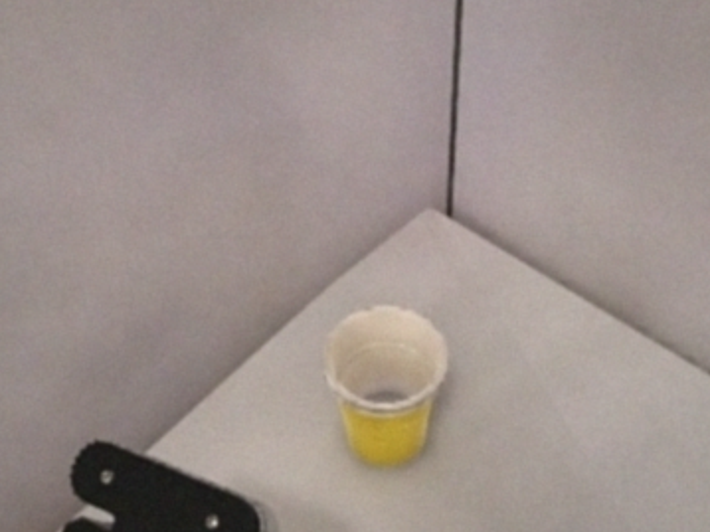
- the cup near x=398, y=366 width across (millimetres): 73
